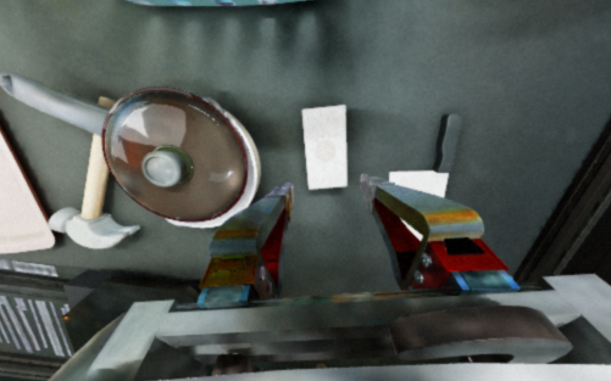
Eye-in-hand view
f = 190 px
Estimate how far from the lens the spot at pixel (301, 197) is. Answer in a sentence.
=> In this image, the depth of the spot at pixel (301, 197) is roughly 20.4 cm.
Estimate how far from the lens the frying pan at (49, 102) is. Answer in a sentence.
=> In this image, the depth of the frying pan at (49, 102) is roughly 14.7 cm.
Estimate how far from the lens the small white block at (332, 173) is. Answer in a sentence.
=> In this image, the depth of the small white block at (332, 173) is roughly 17.3 cm.
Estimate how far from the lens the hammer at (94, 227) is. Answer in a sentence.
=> In this image, the depth of the hammer at (94, 227) is roughly 20.0 cm.
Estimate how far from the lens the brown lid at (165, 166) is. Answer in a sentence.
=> In this image, the depth of the brown lid at (165, 166) is roughly 13.6 cm.
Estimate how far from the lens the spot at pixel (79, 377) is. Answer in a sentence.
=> In this image, the depth of the spot at pixel (79, 377) is roughly 15.4 cm.
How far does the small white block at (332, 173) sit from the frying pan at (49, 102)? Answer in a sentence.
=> As the crow flies, the frying pan at (49, 102) to the small white block at (332, 173) is 23.0 cm.
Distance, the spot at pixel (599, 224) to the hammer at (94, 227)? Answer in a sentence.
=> The actual distance between the spot at pixel (599, 224) and the hammer at (94, 227) is close to 51.8 cm.
